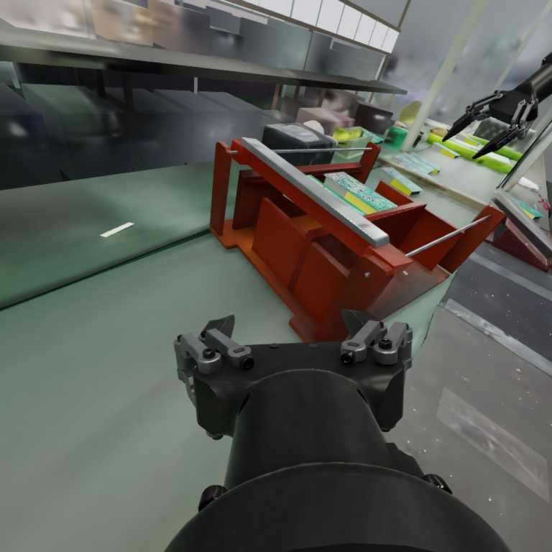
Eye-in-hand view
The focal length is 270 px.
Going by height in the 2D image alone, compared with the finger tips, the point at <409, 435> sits lower.
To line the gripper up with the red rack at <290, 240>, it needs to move 13 millimeters right.
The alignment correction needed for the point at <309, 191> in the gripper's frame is 32 millimeters right and 117 millimeters up.
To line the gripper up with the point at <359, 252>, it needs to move 91 millimeters right.
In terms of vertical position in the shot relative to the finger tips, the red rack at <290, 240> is further up.
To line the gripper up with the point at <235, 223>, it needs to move 89 millimeters left.
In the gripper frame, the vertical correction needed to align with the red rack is 54 millimeters up.
